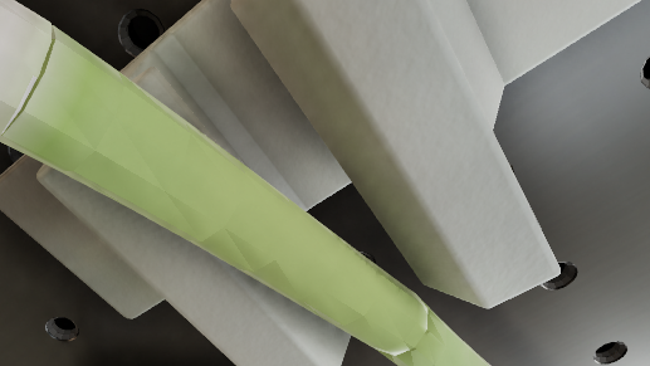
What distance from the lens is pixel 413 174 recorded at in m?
0.035

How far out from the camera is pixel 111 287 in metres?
0.072

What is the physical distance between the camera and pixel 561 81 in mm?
77

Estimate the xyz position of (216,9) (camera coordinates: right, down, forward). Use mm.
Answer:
(-14, -20, 58)

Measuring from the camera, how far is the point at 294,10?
0.098 feet

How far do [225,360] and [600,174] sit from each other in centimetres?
7.2

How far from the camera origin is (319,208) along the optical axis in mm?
79

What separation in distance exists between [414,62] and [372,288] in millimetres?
17

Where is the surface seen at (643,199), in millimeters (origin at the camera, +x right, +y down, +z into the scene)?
(49, 4, 88)

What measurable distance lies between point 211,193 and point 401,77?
0.014m

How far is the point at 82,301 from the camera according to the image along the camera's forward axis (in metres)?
0.080

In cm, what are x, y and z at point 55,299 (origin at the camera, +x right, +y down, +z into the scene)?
(-4.9, 2.1, 7.9)

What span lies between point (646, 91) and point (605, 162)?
0.011 metres

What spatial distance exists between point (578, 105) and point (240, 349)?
0.063m

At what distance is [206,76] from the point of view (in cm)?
6.1

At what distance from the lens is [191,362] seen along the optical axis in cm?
9.0

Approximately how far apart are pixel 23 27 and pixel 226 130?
0.142ft

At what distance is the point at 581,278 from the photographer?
3.70 inches
